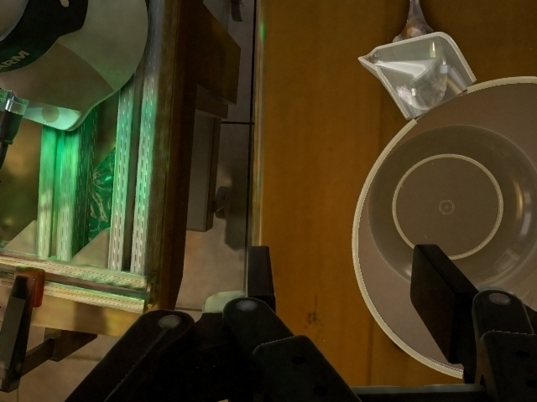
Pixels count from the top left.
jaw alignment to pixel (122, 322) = 16 centimeters to the left, 20 centimeters down
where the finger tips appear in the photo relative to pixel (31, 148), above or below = below
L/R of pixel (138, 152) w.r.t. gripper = left
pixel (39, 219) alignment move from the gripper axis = 23 centimeters to the left, 9 centimeters down
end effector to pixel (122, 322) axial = 31 centimeters
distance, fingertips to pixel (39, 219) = 40 centimeters
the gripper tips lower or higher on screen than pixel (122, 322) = higher
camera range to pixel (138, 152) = 47 centimeters
